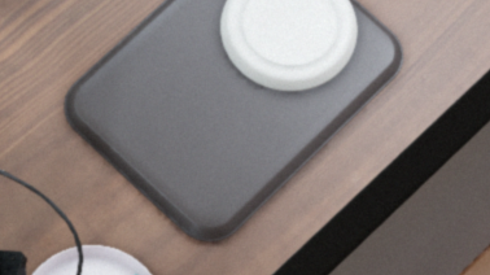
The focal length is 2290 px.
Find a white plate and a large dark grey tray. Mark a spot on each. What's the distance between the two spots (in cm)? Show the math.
White plate: pixel (285, 47), depth ≈ 306.4 cm
Large dark grey tray: pixel (209, 112), depth ≈ 304.4 cm
Difference across the image ≈ 13.4 cm
Depth difference = 306.4 - 304.4 = 2.0 cm
Distance = sqrt(difference across the image^2 + depth difference^2) = sqrt(13.4^2 + 2.0^2) = 13.5 cm
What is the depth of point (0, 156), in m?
3.021
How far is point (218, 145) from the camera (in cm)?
302.5
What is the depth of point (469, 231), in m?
2.133
